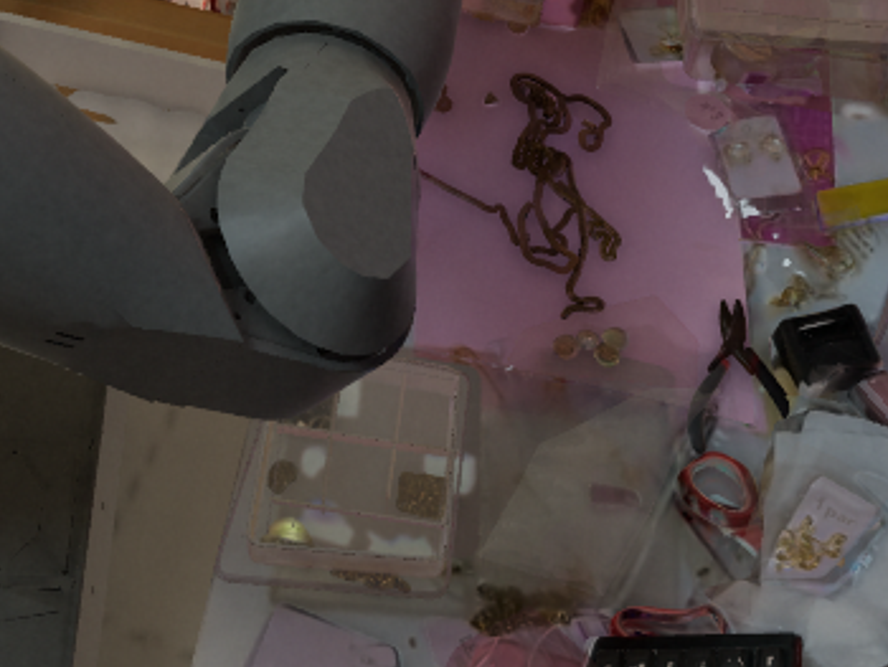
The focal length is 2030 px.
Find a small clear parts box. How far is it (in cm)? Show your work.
Position in the image: (326, 528)
Opposite edges: (246, 462), (461, 485)
Size in pixels = sqrt((461 - 246)^2 + (485 - 462)^2) = 216 px
Real size: about 12.7 cm
Distance = focal length * real size / size in pixels = 2030 * 12.7 / 216 = 119.4 cm
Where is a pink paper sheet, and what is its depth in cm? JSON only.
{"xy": [658, 257], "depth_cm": 135.8}
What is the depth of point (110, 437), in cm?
182.8
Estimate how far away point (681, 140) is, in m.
1.404
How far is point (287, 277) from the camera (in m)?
0.838
